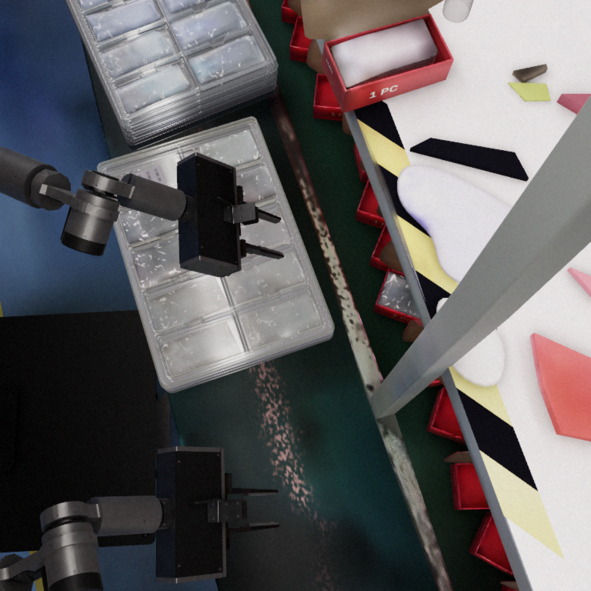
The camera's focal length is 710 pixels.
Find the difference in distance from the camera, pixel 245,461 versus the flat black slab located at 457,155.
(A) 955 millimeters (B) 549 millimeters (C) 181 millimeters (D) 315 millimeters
D
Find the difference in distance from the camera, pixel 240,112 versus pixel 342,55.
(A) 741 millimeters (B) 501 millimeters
B
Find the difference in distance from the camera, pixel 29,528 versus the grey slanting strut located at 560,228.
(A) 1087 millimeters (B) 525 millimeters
A
